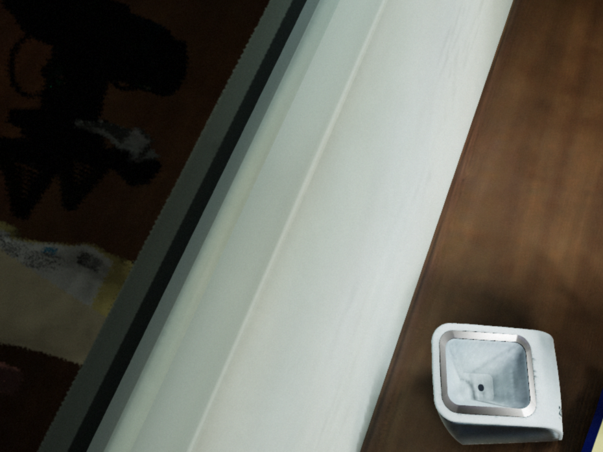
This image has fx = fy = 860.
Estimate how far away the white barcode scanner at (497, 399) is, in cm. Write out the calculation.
Physical size ≈ 10.2 cm
Edge pixels: (494, 326), (499, 443)
Size in pixels = √((499 - 494)² + (443 - 326)²) = 117 px
Depth = focal length × physical size / size in pixels = 860 × 10.2 / 117 = 75.0 cm
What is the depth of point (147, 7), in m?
0.372
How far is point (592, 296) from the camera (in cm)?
83.7
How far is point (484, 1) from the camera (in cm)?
87.6
